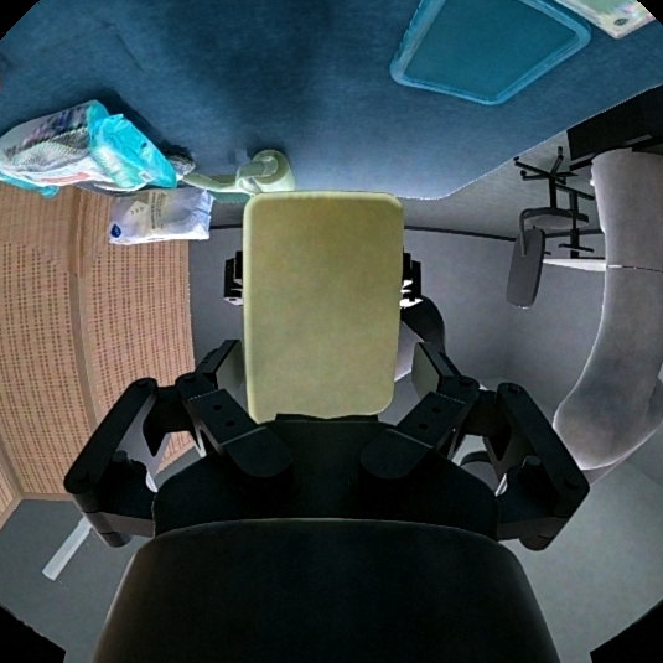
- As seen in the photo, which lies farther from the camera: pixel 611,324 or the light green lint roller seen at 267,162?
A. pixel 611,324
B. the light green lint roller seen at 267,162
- B. the light green lint roller seen at 267,162
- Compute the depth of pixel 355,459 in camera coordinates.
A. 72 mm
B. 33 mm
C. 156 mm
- A. 72 mm
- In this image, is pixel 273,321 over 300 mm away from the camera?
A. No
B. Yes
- A. No
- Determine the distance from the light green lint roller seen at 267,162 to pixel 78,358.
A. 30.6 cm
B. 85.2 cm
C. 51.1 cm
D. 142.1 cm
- B. 85.2 cm
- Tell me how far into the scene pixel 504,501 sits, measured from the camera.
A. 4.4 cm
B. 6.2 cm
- B. 6.2 cm
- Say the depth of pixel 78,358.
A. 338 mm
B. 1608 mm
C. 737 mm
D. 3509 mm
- C. 737 mm
